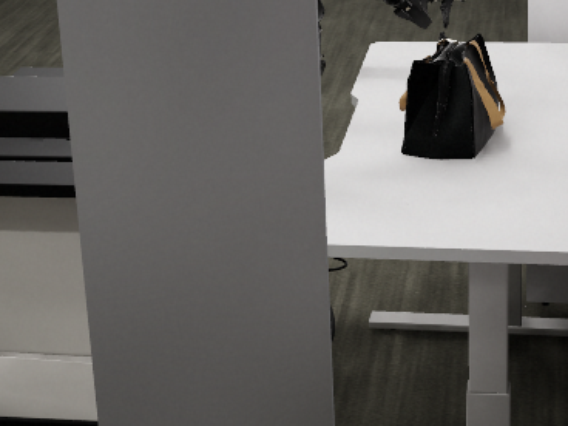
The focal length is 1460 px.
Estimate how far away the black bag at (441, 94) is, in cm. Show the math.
Real size: about 20.8 cm
Edges: (399, 97), (499, 92)
Apparent size = sqrt((499 - 399)^2 + (97 - 92)^2) = 100 px
Distance from the camera = focal length * real size / apparent size = 1460 * 20.8 / 100 = 303.7 cm
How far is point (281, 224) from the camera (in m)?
2.118
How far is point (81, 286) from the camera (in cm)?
311.5
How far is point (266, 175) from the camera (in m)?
2.080
